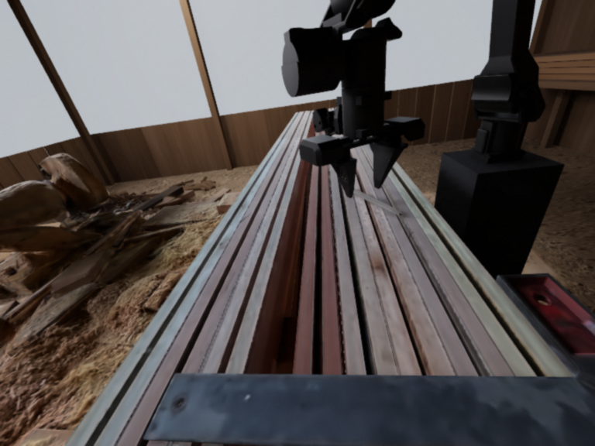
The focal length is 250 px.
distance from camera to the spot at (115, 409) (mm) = 189
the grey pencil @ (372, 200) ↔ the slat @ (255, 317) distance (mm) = 255
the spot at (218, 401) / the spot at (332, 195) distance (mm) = 342
